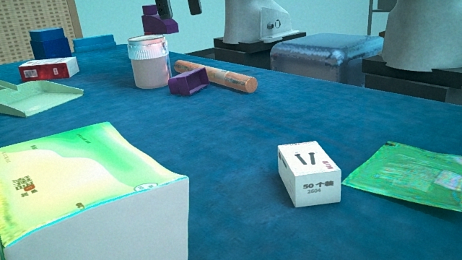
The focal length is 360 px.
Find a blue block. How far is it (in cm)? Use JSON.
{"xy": [102, 43], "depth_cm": 114.4}
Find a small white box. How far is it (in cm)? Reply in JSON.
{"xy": [299, 166], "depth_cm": 28.8}
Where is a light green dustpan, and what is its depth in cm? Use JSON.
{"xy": [53, 96], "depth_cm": 65.7}
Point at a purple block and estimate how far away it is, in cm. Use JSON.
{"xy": [197, 79], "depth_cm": 63.8}
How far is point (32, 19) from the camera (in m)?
1.429
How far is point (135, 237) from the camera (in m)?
0.195
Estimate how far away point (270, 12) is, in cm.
93.8
